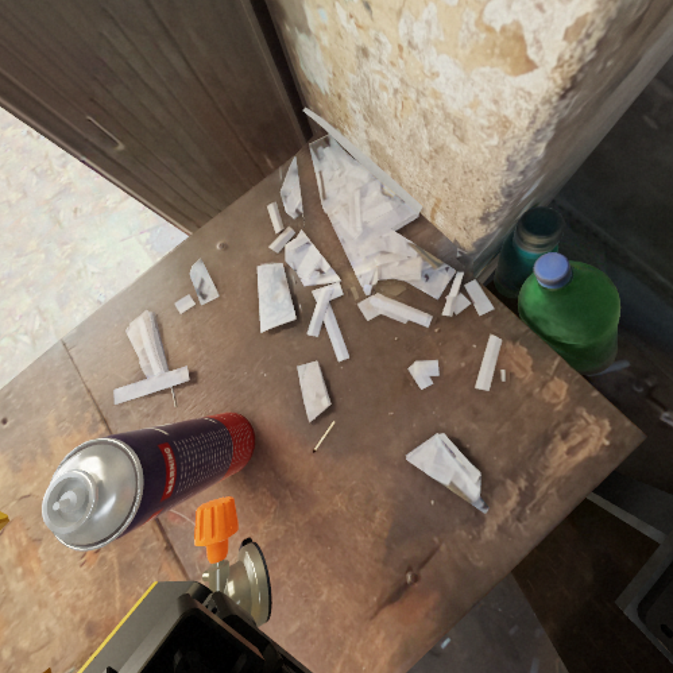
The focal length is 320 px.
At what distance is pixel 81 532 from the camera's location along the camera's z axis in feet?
0.735

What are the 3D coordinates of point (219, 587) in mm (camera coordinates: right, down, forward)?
(-56, 123, 196)

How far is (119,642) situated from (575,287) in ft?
1.204

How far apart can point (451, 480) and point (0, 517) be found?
13.87 inches

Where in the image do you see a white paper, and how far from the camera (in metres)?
[278, 304], 0.384 metres

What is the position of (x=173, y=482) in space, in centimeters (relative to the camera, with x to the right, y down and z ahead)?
(-10.9, 9.3, 25.8)

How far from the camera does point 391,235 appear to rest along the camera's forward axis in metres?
0.359

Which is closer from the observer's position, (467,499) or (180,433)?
(180,433)

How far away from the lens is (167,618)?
11.5 centimetres

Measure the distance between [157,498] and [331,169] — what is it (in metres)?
0.377

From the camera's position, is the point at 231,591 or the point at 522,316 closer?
the point at 231,591

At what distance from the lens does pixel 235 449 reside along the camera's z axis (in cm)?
34.2

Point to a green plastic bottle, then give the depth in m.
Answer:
(580, 309), 0.279 m

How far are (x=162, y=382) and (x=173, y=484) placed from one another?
179mm

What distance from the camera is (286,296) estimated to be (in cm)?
38.6

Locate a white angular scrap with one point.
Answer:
(457, 472)

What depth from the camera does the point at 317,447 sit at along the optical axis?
36.7 centimetres

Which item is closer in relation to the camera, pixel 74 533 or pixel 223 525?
pixel 223 525

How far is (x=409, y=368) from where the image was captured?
353 millimetres

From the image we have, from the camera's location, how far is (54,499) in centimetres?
22.8
